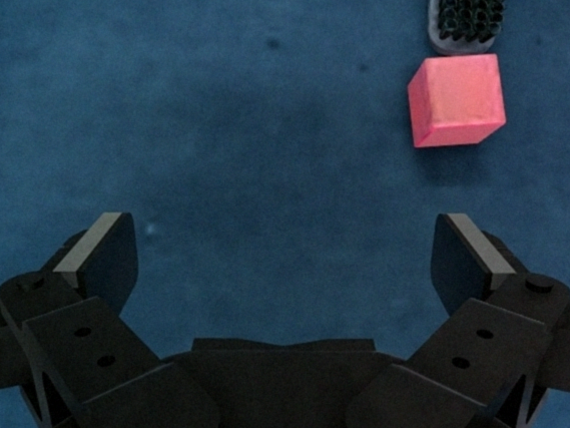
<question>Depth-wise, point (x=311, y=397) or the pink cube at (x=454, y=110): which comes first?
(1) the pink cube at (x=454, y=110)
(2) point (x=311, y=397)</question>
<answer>2</answer>
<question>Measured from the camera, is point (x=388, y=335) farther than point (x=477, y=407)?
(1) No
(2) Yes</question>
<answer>2</answer>
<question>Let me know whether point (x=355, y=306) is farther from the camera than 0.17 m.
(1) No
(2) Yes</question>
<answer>2</answer>
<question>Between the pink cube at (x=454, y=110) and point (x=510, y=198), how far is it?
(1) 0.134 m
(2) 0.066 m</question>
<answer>2</answer>
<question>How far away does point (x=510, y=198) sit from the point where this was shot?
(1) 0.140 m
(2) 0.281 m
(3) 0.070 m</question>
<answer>2</answer>
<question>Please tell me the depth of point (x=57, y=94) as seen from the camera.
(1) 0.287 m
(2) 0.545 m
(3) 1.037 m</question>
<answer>1</answer>
